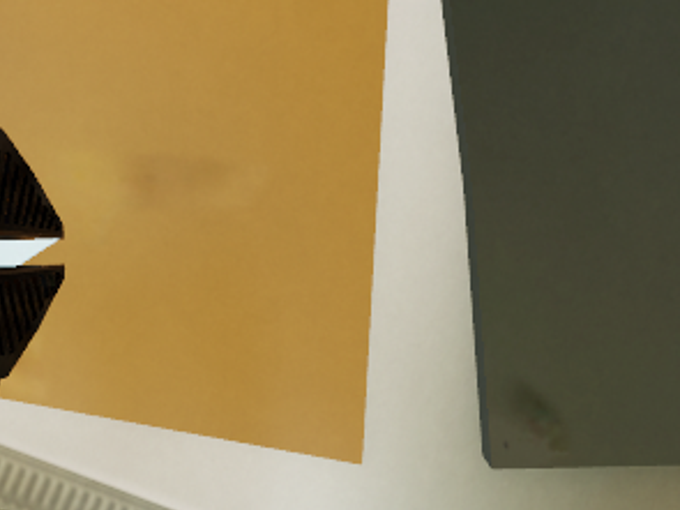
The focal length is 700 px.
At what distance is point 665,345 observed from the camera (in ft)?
1.03

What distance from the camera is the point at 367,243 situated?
317mm

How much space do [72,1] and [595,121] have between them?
231mm

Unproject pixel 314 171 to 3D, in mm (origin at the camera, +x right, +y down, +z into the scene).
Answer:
(-12, -37, 313)

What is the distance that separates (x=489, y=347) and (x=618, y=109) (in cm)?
11.3

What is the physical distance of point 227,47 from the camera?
305 mm

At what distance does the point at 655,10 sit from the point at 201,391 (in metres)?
0.25

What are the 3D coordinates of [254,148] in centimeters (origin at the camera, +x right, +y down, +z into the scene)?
(-3.9, -4.8, 31.0)

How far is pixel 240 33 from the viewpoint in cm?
30.5

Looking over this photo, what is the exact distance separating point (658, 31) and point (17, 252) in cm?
26.3

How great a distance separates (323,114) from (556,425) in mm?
168

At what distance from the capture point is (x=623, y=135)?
30.3cm

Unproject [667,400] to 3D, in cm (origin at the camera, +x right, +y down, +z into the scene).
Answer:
(13.9, 6.1, 31.5)

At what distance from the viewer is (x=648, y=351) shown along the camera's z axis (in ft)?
1.03

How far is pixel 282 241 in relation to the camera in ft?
1.03

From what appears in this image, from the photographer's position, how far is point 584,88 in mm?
300

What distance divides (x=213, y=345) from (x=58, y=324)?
0.07 meters

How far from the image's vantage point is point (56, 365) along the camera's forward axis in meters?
0.32
